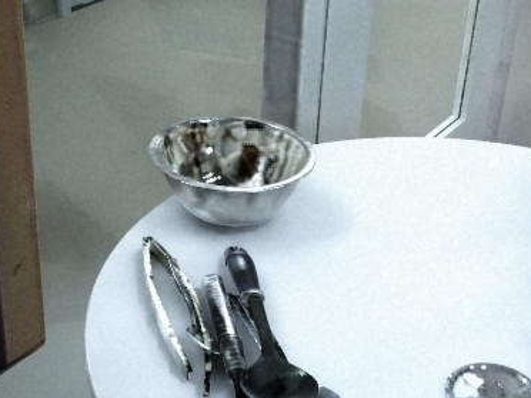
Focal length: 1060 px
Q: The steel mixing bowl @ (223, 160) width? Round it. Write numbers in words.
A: eighteen centimetres
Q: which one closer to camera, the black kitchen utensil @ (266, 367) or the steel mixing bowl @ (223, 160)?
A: the black kitchen utensil
